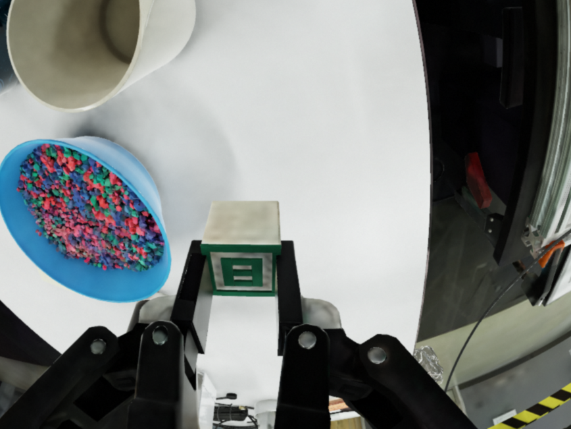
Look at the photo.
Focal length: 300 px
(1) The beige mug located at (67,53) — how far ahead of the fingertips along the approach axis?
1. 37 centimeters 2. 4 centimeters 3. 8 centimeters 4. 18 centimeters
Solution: 3
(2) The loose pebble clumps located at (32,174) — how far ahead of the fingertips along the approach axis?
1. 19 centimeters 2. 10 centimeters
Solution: 2
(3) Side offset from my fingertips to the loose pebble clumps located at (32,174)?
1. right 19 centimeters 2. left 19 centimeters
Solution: 2
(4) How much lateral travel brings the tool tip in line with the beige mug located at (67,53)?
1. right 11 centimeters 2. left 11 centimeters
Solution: 2
